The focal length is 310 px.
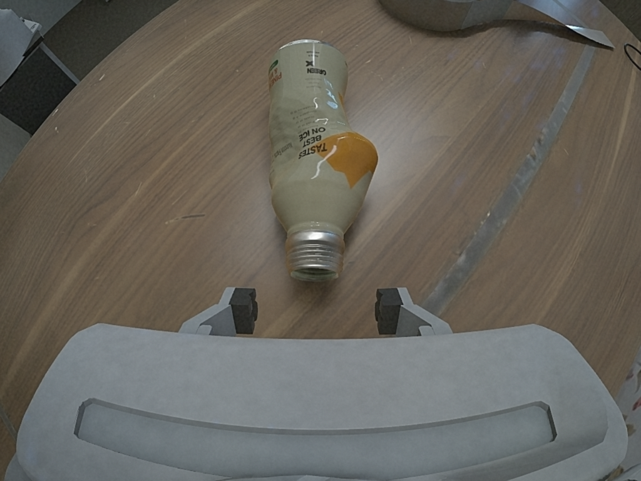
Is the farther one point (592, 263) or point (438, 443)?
point (592, 263)

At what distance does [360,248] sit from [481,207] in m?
0.12

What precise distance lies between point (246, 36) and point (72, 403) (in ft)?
1.17

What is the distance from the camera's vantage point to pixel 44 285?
9.40 inches

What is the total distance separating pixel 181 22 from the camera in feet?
0.98

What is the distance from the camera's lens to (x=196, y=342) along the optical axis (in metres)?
0.10

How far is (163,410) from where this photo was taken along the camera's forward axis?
0.07 metres

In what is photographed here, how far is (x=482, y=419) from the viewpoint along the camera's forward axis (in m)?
0.07

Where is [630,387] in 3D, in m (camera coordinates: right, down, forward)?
(0.357, 0.169, 0.206)

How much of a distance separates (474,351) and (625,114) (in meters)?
0.49

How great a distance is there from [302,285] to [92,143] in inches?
10.72

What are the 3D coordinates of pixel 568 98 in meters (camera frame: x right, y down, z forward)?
(0.309, -0.177, 0.279)

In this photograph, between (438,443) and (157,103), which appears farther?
(157,103)

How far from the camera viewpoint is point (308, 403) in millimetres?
80

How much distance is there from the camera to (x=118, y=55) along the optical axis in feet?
0.96

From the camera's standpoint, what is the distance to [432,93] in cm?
27.4
